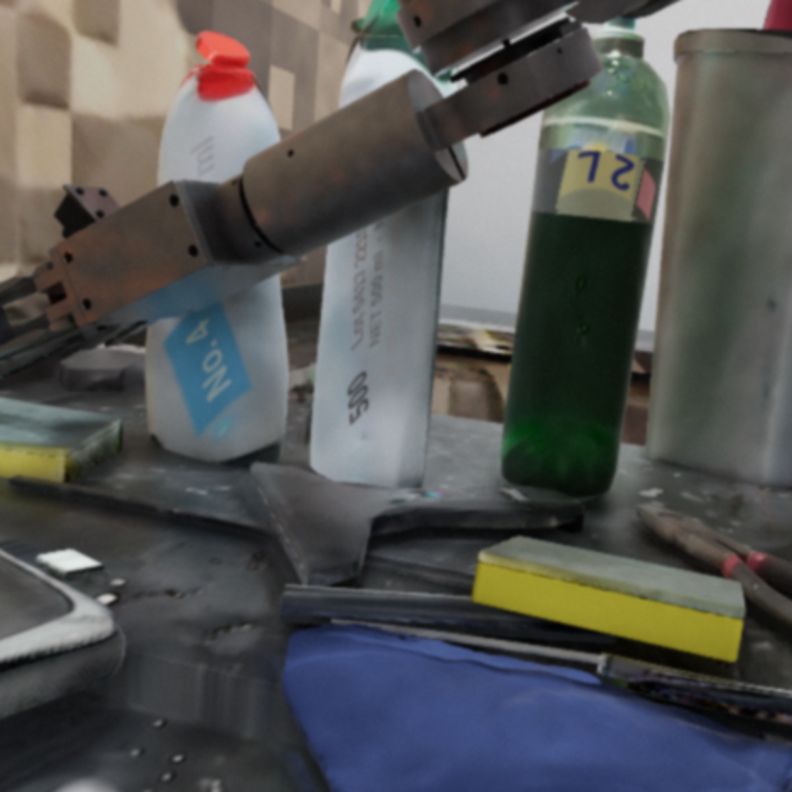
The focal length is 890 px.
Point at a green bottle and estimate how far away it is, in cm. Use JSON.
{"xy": [566, 309], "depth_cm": 50.9}
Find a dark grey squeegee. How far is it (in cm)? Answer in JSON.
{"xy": [321, 507], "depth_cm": 44.3}
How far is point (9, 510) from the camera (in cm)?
43.8
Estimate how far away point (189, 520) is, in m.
0.45
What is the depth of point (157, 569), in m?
0.39
